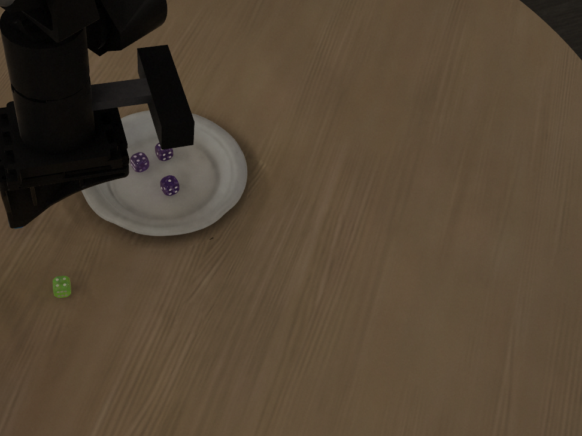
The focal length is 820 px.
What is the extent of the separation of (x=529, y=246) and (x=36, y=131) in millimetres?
455

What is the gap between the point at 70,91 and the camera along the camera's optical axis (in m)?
0.576

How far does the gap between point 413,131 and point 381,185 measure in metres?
0.085

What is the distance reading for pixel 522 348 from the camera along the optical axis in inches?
27.86

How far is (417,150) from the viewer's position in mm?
840

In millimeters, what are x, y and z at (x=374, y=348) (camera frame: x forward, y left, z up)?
(693, -70, -109)

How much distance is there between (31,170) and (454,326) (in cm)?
37.4

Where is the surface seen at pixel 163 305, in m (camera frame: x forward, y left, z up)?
(0.697, 0.108, -0.075)

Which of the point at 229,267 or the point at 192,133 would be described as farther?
the point at 229,267

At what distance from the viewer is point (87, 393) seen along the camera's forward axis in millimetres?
641

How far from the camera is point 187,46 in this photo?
2.961 feet

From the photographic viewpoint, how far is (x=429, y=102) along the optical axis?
885 millimetres

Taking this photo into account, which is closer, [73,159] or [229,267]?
[73,159]

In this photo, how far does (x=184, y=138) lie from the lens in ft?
2.042

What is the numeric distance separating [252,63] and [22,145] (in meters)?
0.340

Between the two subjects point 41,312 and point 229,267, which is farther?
point 229,267

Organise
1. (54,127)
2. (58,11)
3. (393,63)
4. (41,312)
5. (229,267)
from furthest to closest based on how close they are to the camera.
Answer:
(393,63) > (229,267) > (41,312) > (54,127) > (58,11)

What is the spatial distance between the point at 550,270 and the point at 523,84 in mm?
250

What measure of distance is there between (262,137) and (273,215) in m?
0.099

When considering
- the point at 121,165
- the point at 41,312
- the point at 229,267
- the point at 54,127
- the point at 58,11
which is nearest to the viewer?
the point at 58,11

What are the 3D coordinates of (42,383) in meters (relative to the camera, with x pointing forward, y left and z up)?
(0.642, 0.195, -0.130)

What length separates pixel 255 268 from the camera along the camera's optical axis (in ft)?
2.395

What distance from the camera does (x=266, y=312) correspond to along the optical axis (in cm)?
70.3
